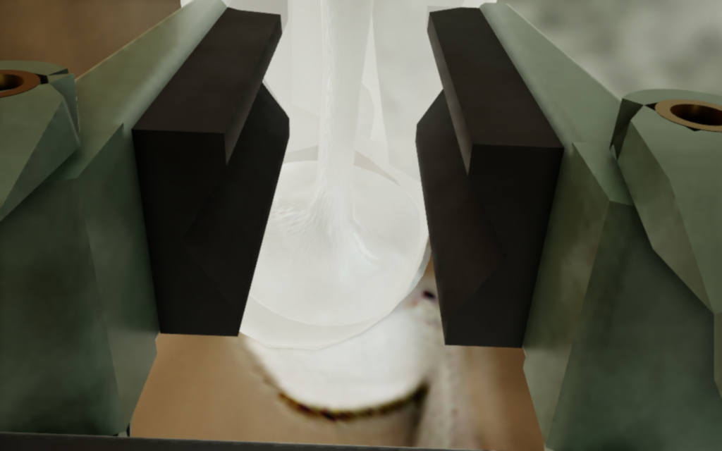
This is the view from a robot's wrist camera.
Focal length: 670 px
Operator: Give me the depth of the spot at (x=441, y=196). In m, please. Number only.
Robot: 0.081
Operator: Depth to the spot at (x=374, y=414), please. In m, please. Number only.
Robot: 0.165
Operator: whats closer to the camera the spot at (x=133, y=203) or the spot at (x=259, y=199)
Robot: spot at (x=133, y=203)
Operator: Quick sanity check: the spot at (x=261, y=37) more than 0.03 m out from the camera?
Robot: Yes.
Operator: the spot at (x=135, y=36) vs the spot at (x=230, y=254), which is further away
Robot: spot at (x=135, y=36)
